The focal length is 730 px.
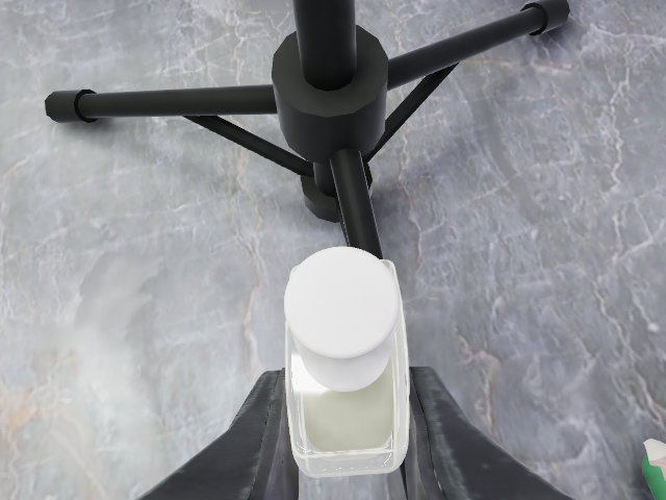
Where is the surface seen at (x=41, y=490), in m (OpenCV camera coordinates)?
(-0.083, 0.068, 0.208)

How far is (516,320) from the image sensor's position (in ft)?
0.732

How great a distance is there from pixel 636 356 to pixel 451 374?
0.055 metres

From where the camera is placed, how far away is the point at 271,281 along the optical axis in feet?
0.756

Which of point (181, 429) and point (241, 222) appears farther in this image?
point (241, 222)

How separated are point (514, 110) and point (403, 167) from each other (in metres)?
0.045

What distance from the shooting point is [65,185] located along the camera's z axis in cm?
24.7

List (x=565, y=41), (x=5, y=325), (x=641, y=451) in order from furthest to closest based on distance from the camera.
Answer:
(x=565, y=41) → (x=5, y=325) → (x=641, y=451)

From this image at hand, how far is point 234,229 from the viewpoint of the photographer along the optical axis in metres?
0.238

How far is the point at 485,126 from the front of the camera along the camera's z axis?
0.822 feet

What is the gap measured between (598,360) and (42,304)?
0.171 m

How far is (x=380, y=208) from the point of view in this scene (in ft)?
0.786

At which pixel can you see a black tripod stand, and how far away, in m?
(313, 63), 0.161 m

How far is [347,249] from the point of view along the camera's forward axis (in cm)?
9.9

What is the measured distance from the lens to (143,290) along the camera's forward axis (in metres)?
0.231

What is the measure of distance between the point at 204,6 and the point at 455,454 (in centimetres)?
22.5

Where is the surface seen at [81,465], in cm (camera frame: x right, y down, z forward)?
(-7.2, 6.2, 21.0)

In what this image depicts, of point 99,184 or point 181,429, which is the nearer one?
point 181,429

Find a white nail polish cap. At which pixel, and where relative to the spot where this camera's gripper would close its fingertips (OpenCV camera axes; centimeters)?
(342, 342), offset (-0.1, -0.7, -4.5)
